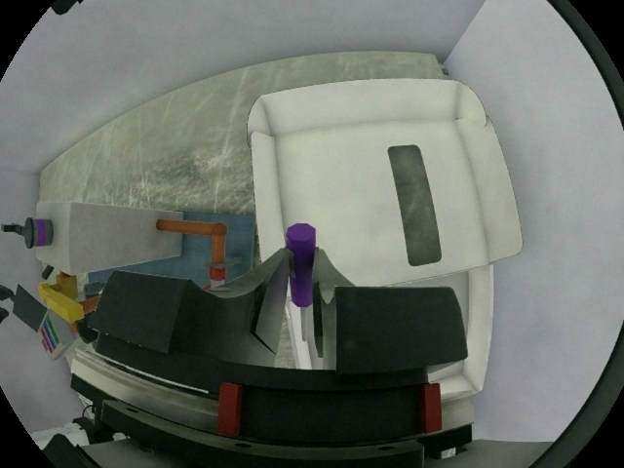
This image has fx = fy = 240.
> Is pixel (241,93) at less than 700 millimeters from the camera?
Yes.
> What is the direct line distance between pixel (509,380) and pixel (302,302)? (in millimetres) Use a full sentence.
From pixel (509,380) to pixel (302,302) it is 378 millimeters.
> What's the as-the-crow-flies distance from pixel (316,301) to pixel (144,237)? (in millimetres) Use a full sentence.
The actual distance between pixel (316,301) and pixel (144,237) is close to 266 millimeters.
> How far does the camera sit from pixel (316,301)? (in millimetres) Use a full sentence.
Along the camera's viewing axis, pixel (316,301) is 81 millimeters out.
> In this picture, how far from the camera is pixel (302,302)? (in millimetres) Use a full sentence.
The distance from the camera to pixel (302,302) is 164 millimeters.
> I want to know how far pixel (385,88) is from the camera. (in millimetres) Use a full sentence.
From the viewpoint of this photo, pixel (385,88) is 251 millimeters away.
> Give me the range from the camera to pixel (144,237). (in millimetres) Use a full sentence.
Relative to the camera, pixel (144,237) sits at a depth of 246 millimeters.
